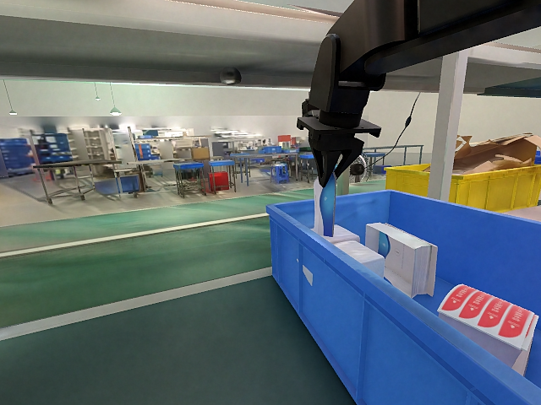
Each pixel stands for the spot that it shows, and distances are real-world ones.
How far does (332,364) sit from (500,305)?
8.98 inches

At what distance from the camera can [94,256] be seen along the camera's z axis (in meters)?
0.699

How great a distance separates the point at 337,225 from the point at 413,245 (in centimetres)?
16.5

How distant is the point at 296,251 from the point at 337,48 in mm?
300

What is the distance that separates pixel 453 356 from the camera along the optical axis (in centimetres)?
15.1

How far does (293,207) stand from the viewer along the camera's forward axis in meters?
0.529

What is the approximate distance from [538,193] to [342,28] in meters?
1.219

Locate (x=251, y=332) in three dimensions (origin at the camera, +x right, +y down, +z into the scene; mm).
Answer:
(-31, 212, 385)

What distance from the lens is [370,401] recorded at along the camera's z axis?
0.854ft

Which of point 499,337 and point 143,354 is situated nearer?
point 499,337

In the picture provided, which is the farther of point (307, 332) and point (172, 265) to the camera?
point (172, 265)

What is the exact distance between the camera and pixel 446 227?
476mm

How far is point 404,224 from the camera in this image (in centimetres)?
57.4

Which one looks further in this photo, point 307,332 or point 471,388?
point 307,332

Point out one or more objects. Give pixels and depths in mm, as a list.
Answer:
- red sticker sheet [493, 320]: 285 mm
- brown wrapping paper [520, 152]: 997 mm

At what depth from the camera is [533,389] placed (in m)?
0.123

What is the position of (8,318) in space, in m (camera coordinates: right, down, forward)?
(-0.495, 0.221, 0.451)

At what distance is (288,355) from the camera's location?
0.341 metres
